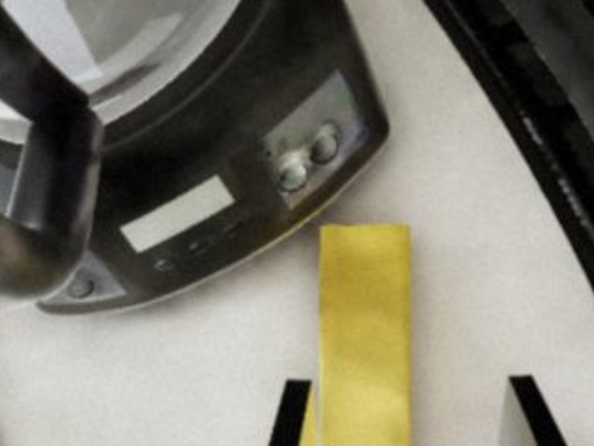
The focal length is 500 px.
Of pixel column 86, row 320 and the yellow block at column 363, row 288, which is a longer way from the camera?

pixel column 86, row 320

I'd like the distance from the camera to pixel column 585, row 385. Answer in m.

0.158

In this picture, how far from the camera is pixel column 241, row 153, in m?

0.153

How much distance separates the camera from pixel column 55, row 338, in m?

0.195

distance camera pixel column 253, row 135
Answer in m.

0.152

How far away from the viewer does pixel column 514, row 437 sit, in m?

0.103

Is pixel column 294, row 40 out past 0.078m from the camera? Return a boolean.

true

